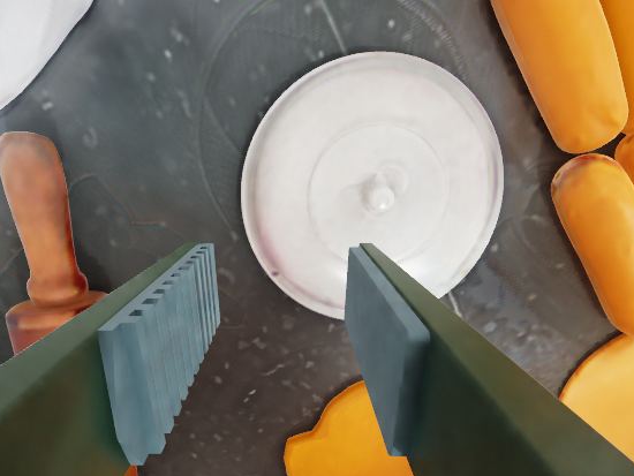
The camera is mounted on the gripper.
The dough roll at pixel [606, 205], left of the hand or right of it?
Right.
The white pot lid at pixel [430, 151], left of the hand or right of it?
Right.
The brown wooden rolling pin at pixel [36, 220], left of the hand or right of it?
Left.
Pixel [327, 98], left of the hand or right of it?
Right.
